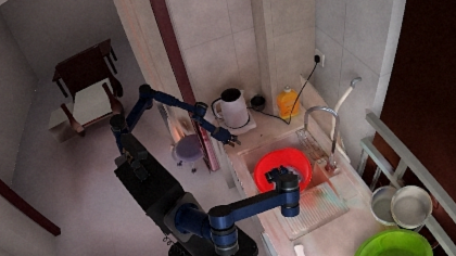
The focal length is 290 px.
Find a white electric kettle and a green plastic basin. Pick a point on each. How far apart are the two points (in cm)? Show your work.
White electric kettle: at (231, 107), depth: about 170.5 cm
Green plastic basin: at (397, 255), depth: about 120.4 cm
Difference across the image: about 112.4 cm
Depth difference = 170.5 - 120.4 = 50.1 cm
Total distance = sqrt(difference across the image^2 + depth difference^2) = sqrt(112.4^2 + 50.1^2) = 123.1 cm
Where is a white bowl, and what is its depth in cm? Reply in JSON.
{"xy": [419, 205], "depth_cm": 124.1}
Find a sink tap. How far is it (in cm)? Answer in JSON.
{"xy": [332, 112], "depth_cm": 131.8}
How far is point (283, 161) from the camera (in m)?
1.893
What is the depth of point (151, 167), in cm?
112.8
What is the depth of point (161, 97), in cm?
149.5
